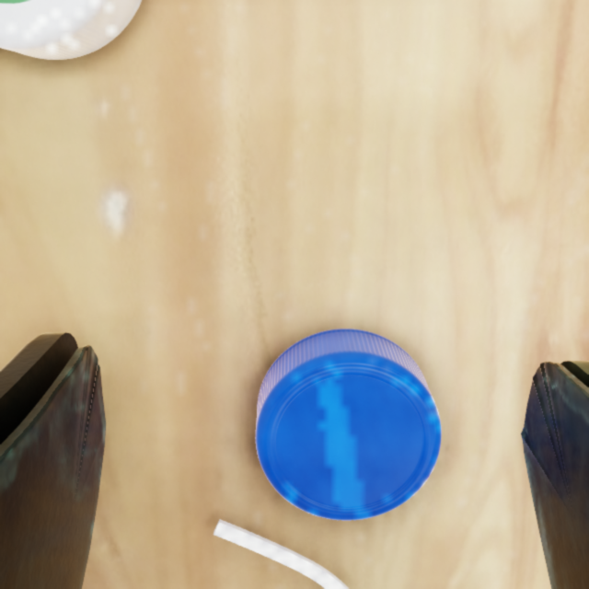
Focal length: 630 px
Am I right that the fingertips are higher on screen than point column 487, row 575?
Yes.
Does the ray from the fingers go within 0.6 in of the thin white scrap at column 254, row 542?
No.
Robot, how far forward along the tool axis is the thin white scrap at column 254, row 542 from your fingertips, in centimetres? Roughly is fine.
The thin white scrap at column 254, row 542: 3 cm.
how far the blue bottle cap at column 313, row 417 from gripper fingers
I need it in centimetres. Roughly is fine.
Looks like 2 cm.
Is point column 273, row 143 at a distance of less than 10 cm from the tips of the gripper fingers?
Yes.
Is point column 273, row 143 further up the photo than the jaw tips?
Yes.
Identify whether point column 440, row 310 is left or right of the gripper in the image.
Confirmed: right.
